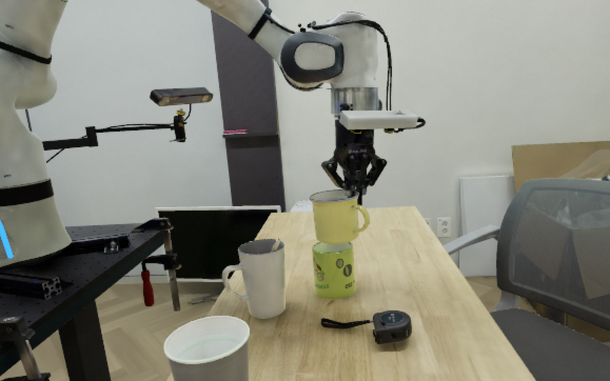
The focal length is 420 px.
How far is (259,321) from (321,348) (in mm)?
148

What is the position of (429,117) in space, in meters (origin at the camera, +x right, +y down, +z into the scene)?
(0.697, -0.406, 2.298)

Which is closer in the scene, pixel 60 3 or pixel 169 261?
pixel 60 3

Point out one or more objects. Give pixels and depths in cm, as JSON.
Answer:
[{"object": "tape measure", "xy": [391, 321], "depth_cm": 66.0}, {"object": "tall mug", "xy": [264, 266], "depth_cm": 74.3}, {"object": "green mug", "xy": [326, 273], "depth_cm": 81.4}, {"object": "yellow cup", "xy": [340, 222], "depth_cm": 77.2}]

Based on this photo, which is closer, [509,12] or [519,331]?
[519,331]

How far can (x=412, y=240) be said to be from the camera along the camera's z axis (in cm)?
111.8

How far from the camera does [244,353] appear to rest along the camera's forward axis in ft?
1.511

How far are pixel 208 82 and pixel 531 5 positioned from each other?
1.767 meters

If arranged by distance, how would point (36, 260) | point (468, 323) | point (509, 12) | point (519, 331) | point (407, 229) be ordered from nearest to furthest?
point (468, 323) < point (36, 260) < point (519, 331) < point (407, 229) < point (509, 12)

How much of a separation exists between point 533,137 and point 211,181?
1.839 meters

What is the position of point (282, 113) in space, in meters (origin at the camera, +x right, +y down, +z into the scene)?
(-0.115, -0.439, 2.388)

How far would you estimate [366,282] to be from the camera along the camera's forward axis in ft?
2.907

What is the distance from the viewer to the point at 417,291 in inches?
32.61

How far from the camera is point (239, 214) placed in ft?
7.416

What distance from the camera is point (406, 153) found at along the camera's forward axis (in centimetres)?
235.4

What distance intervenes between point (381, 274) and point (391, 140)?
5.041ft

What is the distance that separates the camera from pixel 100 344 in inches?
35.71

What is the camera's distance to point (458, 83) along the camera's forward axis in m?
2.243
